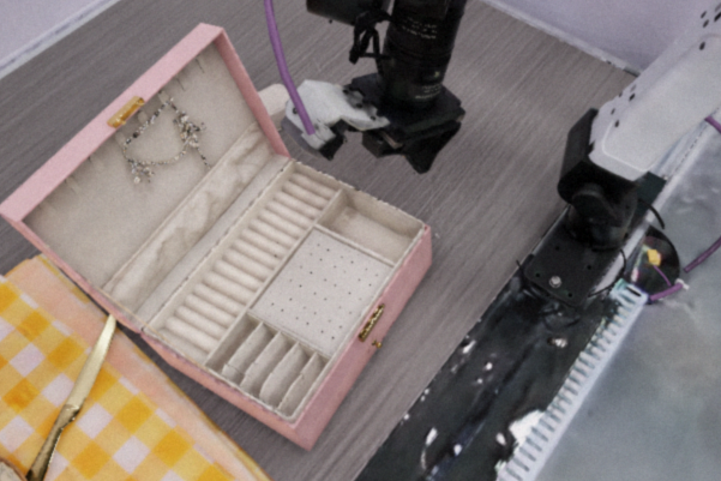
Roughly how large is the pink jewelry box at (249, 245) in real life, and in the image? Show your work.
Actual size ≈ 31.7 cm
Edge pixels: (101, 112), (371, 355)
Size in the image = √((371 − 101)² + (355 − 112)²) = 363 px
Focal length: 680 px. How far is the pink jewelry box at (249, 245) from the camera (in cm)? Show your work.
Distance = focal length × actual size / size in the image = 680 × 31.7 / 363 = 59.4 cm
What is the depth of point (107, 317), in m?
0.709
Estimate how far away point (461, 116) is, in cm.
62.5
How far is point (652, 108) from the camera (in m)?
0.554
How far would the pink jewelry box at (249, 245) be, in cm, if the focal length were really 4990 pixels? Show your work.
Distance = focal length × actual size / size in the image = 4990 × 31.7 / 363 = 435.8 cm
